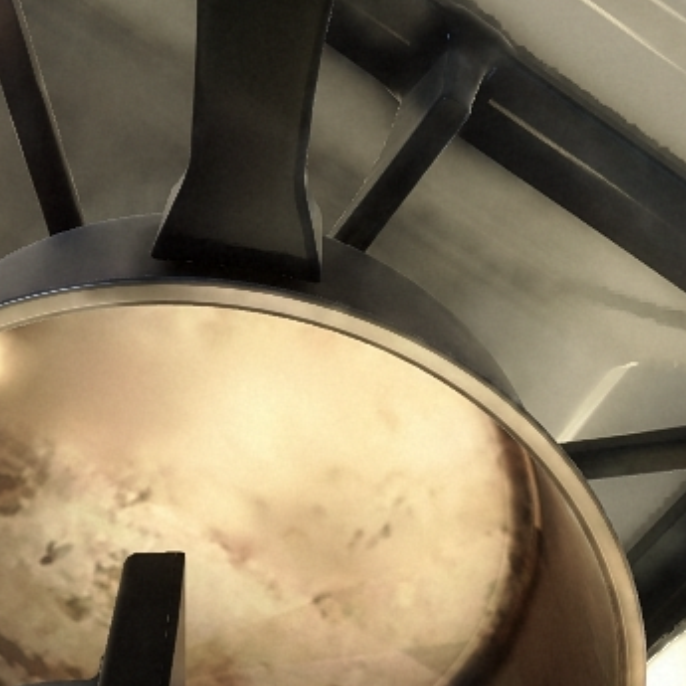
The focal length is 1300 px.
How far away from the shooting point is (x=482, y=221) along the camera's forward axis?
30.5cm

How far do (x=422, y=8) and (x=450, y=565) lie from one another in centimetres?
11.7

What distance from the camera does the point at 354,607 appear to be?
0.286 metres

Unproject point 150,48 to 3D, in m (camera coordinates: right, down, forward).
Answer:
(-0.044, -0.068, 0.294)

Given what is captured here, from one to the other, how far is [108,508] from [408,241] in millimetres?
98

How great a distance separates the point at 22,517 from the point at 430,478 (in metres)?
0.086

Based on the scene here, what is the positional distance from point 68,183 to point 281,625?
4.27 inches

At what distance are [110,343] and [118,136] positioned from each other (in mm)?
67

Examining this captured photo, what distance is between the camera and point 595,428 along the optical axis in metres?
0.338

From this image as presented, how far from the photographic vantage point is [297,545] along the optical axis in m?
0.279

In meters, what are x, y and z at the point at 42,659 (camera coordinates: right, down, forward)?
(-0.067, 0.070, 0.288)

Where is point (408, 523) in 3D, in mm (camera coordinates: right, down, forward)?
(14, 38, 278)

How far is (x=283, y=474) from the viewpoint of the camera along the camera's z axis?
27.2 centimetres

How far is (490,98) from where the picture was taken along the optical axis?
0.265 m

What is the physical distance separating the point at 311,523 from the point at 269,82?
116mm

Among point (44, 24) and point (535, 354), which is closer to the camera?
point (44, 24)

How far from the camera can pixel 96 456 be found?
0.880 feet

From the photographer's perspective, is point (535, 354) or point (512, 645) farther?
point (535, 354)

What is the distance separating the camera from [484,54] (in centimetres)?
25.9

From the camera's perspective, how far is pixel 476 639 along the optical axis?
0.291 metres
